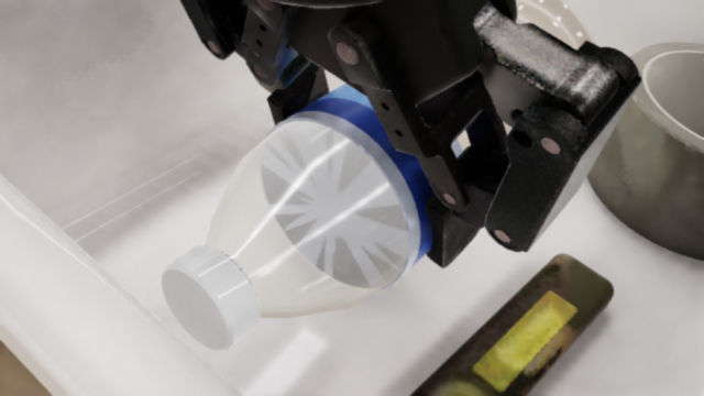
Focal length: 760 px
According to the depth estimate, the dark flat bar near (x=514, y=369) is 240mm from the camera.
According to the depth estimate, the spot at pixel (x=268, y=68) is 232mm from the camera.
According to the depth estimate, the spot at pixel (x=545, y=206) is 174mm from the camera.
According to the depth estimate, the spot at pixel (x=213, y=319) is 200mm from the camera.
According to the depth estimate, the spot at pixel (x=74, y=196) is 272mm from the camera.
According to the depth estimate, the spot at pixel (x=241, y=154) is 318mm from the camera.
